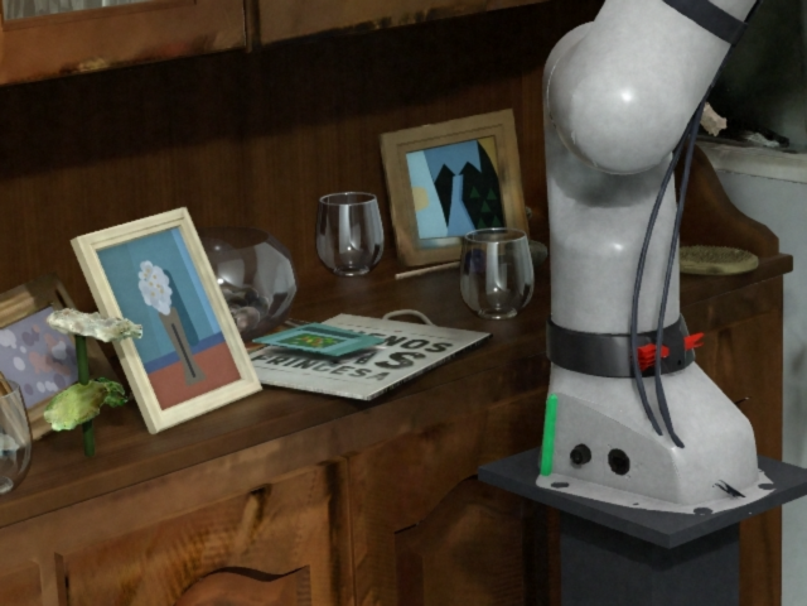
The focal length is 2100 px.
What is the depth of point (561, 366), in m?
1.798
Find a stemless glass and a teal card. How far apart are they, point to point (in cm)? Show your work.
Stemless glass: pixel (344, 240), depth ≈ 250.7 cm
Teal card: pixel (290, 338), depth ≈ 221.4 cm
Offset across the image ≈ 12.2 cm
Depth offset = 250.7 - 221.4 = 29.3 cm
Straight-line distance = √(offset across the image² + depth offset²) = √(12.2² + 29.3²) = 31.7 cm
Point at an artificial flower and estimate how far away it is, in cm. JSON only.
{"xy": [83, 410], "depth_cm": 189.8}
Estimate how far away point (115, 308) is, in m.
1.999
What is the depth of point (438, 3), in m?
2.244
